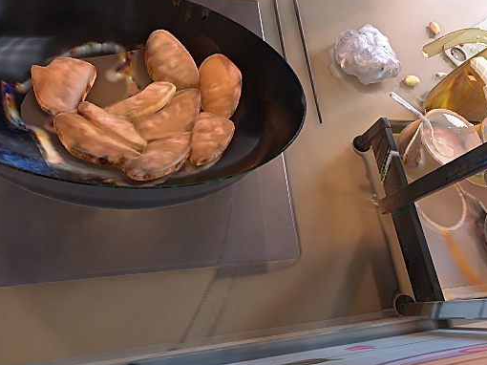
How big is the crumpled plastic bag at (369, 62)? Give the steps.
Actual size ≈ 8.9 cm
Edges: (352, 28), (379, 82)
Apparent size = √((379 - 352)² + (82 - 28)²) = 60 px
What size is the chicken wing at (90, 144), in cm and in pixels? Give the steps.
Actual size ≈ 7.6 cm
Edges: (53, 120), (122, 164)
Apparent size = √((122 - 53)² + (164 - 120)²) = 82 px
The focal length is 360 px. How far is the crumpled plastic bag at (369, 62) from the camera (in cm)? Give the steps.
Distance from the camera = focal length · actual size / apparent size = 360 · 8.9 / 60 = 53.4 cm
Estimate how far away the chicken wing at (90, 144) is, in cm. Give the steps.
Distance from the camera = focal length · actual size / apparent size = 360 · 7.6 / 82 = 33.4 cm
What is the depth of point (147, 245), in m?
0.37
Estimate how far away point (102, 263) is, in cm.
35.7
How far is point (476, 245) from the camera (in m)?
0.44
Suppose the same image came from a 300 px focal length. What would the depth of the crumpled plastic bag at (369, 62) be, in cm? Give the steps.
Distance from the camera = focal length · actual size / apparent size = 300 · 8.9 / 60 = 44.5 cm
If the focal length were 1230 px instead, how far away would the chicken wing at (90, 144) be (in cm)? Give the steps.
Distance from the camera = focal length · actual size / apparent size = 1230 · 7.6 / 82 = 114.0 cm
